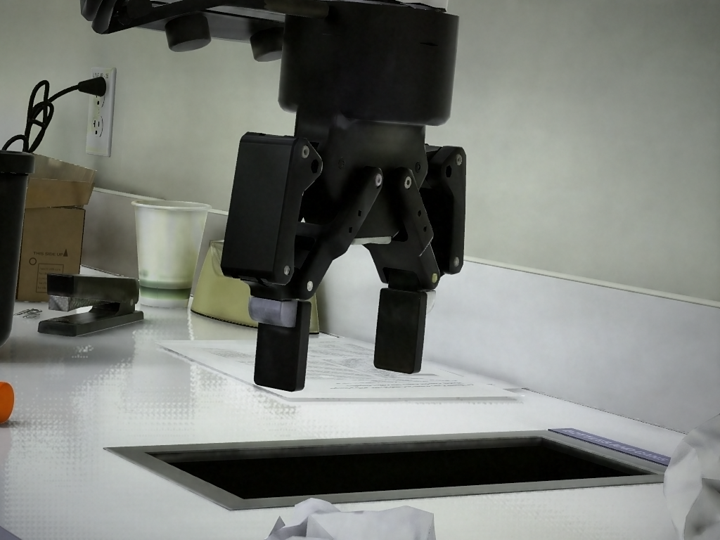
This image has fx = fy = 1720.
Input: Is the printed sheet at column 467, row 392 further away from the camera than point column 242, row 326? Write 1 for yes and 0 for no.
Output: 0
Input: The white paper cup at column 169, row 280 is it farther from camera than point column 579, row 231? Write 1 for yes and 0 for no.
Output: 1
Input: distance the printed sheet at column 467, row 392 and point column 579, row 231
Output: 0.17 m
